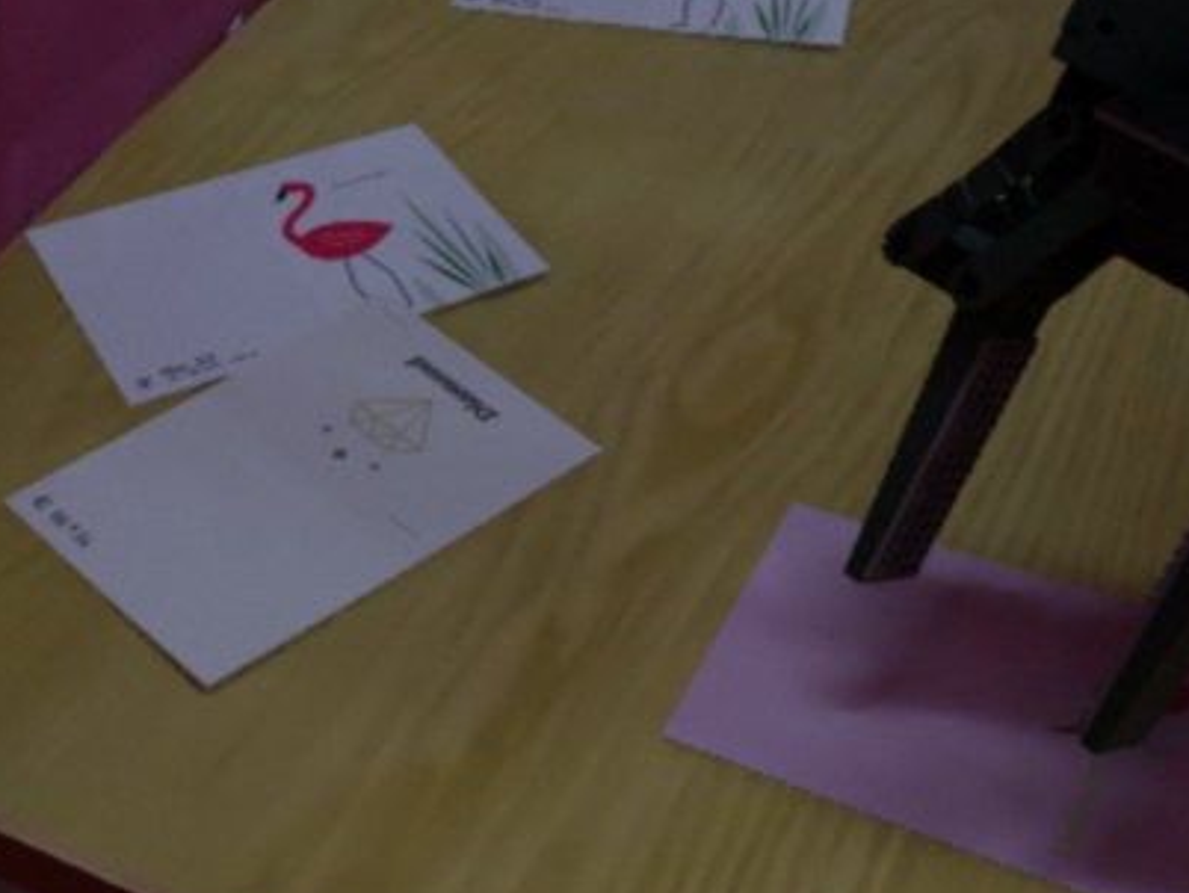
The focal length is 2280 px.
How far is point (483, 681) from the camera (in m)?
0.578
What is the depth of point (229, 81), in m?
0.795
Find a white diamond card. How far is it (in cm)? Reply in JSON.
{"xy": [377, 427], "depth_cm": 65.2}
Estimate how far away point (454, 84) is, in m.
0.788
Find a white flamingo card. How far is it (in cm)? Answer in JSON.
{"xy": [193, 317], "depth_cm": 69.4}
